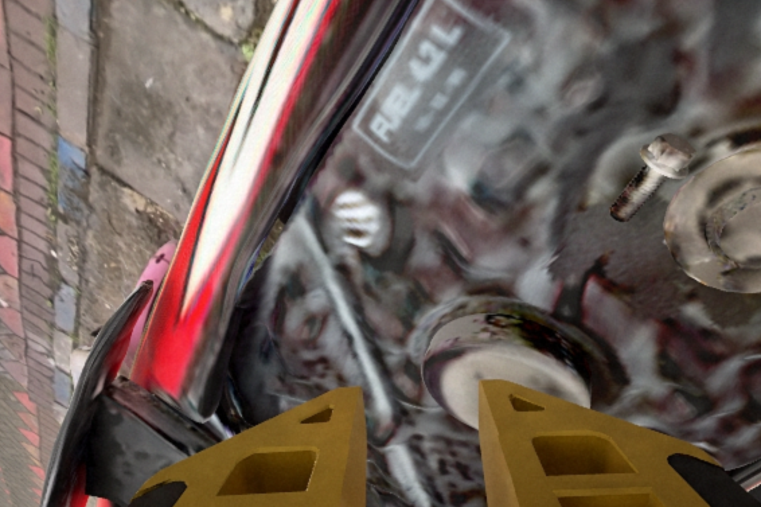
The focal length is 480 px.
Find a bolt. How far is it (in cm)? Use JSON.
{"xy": [644, 183], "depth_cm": 13.6}
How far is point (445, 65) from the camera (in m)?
0.135
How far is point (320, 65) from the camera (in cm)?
16.8
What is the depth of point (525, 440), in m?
0.065
